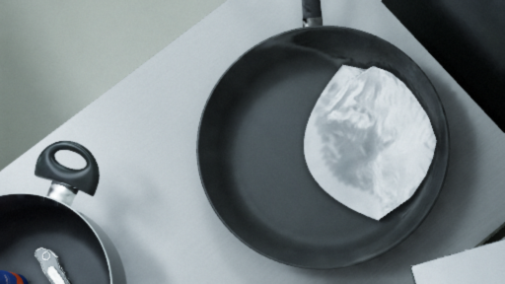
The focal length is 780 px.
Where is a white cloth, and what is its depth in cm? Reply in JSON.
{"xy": [381, 122], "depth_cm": 98.7}
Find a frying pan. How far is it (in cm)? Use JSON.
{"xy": [278, 178], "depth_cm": 100.3}
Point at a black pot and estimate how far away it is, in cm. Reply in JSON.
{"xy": [54, 212], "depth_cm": 101.4}
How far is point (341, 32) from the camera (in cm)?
99.1
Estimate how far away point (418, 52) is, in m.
1.027
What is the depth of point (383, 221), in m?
0.971
